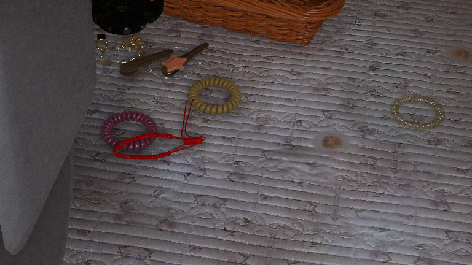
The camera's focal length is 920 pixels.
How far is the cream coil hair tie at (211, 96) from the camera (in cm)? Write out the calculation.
True size ≈ 5.3 cm
Edge pixels: (188, 96), (241, 96)
Size in pixels = 241 - 188 = 53 px
Distance = focal length × true size / size in pixels = 920 × 5.3 / 53 = 92.0 cm
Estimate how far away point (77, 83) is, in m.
0.367
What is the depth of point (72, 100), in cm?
36.4
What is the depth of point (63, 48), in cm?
34.4
